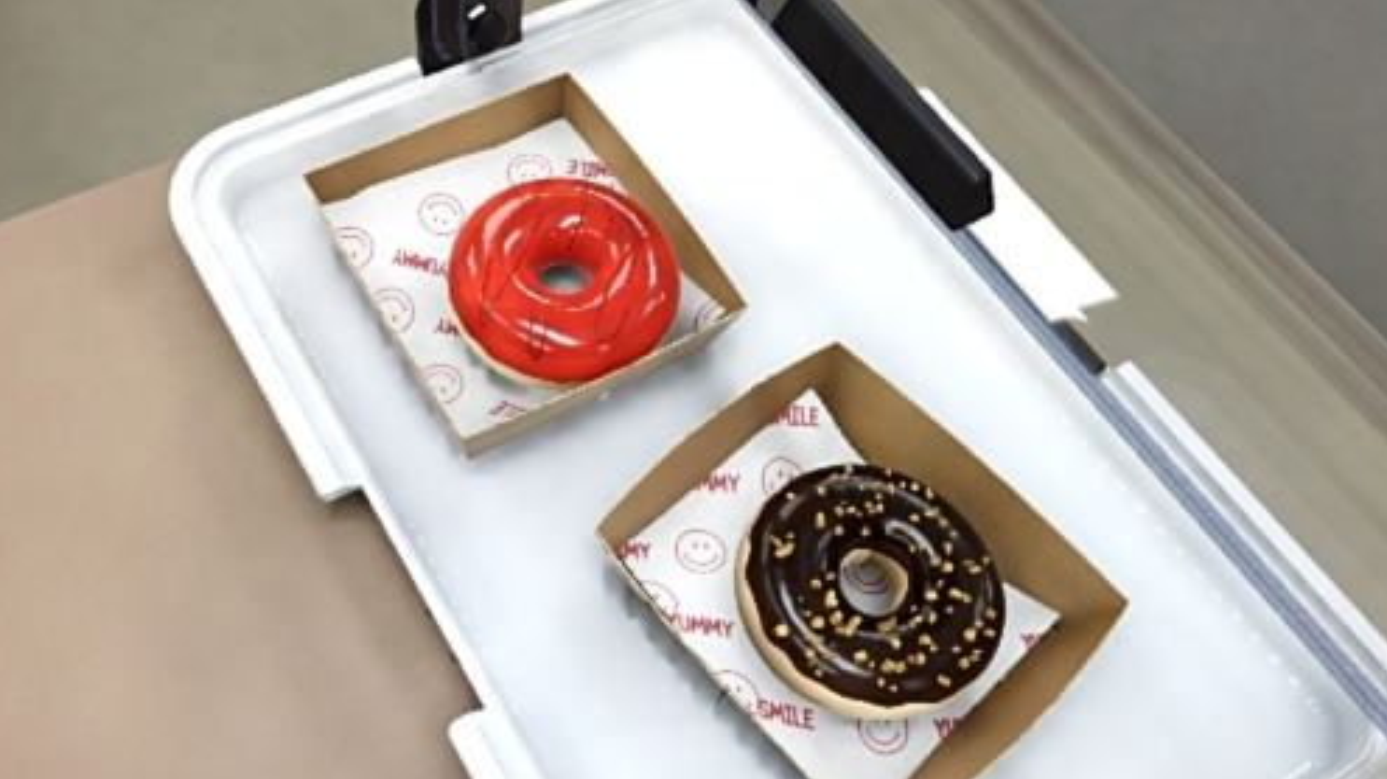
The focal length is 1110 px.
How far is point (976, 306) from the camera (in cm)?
47.3
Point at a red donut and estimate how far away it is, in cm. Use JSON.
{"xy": [578, 231], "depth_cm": 44.0}
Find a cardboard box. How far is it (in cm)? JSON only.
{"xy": [990, 732], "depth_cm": 37.5}
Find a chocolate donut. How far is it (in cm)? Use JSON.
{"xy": [931, 547], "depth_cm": 38.8}
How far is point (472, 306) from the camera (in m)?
0.421
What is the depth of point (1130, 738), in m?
0.397
